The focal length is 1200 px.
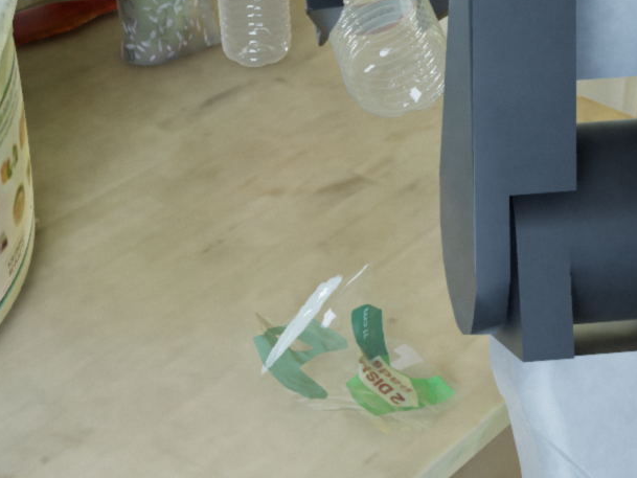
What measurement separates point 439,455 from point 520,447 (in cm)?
28.5

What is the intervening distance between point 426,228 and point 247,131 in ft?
0.611

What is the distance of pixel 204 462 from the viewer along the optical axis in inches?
26.37

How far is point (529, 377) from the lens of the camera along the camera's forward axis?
1.150 feet

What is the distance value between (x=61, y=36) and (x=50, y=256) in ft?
1.074

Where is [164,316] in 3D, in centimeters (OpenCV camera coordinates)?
(-9.9, 5.0, 77.0)

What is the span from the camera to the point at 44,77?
1022 millimetres

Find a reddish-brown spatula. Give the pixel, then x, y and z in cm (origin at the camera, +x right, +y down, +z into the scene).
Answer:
(70, 16), at (-22.6, -20.3, 109.0)

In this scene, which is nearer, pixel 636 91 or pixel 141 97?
pixel 141 97

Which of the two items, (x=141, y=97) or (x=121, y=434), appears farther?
(x=141, y=97)

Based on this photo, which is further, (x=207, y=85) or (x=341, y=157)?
(x=207, y=85)

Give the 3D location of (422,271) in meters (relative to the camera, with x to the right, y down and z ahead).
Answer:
(0.069, 0.022, 0.799)

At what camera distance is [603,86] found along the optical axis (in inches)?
95.69

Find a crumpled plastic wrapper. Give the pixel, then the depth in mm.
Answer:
(370, 381), 685 mm

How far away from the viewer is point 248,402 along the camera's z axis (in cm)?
70.7

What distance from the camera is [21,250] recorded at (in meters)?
0.776

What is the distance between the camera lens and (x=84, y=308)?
779 millimetres

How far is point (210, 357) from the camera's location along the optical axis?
0.738 m

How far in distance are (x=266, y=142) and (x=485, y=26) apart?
0.614 metres
